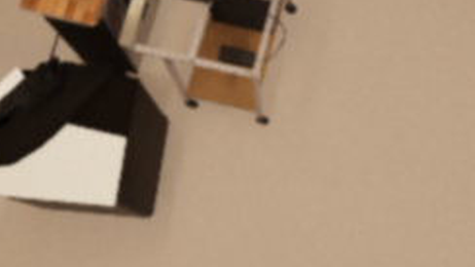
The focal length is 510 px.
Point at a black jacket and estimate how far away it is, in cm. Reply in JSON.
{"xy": [34, 117], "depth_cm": 155.3}
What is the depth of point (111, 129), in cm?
158.2
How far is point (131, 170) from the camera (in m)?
1.646
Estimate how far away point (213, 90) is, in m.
1.956
